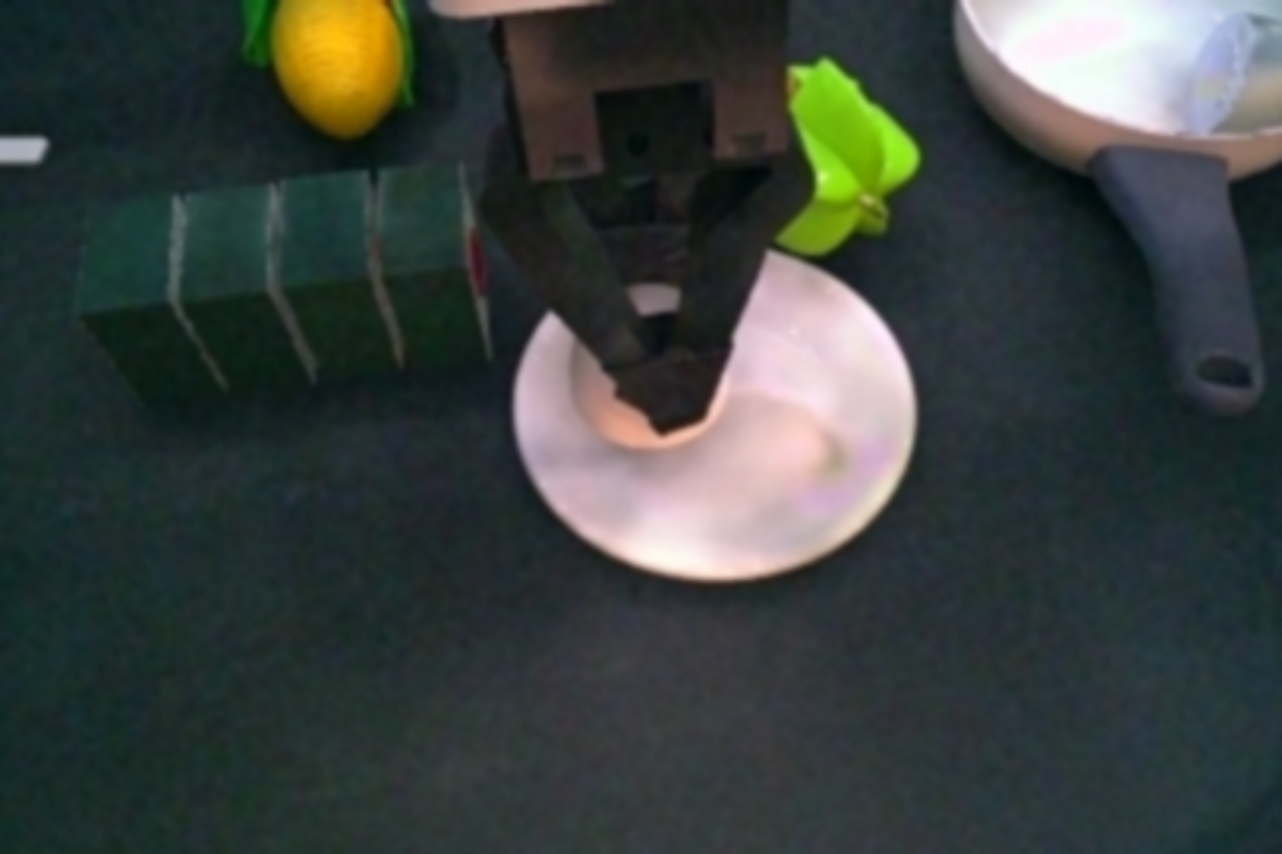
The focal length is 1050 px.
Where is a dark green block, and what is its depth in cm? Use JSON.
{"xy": [140, 275], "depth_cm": 24.5}
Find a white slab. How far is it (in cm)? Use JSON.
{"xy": [17, 149], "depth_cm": 32.0}
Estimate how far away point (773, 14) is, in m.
0.121
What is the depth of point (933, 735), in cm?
22.7
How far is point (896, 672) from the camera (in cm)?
23.4
